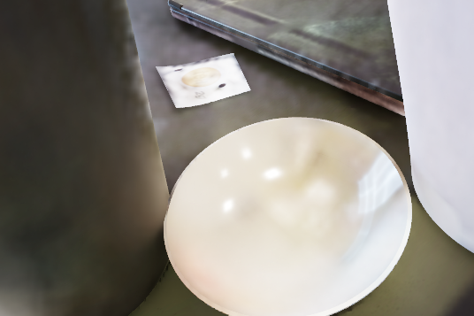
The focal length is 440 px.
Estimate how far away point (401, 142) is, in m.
0.380
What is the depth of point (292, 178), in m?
0.365
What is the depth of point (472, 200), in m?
0.257
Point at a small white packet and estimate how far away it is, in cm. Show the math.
Location: (194, 76)
Endpoints: (166, 87), (243, 74)
Apparent size = √((243 − 166)² + (87 − 74)²) = 78 px
Actual size ≈ 8.8 cm
Depth = focal length × actual size ÷ apparent size = 440 × 8.8 ÷ 78 = 49.6 cm
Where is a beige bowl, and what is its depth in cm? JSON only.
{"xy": [226, 234], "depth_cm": 34.5}
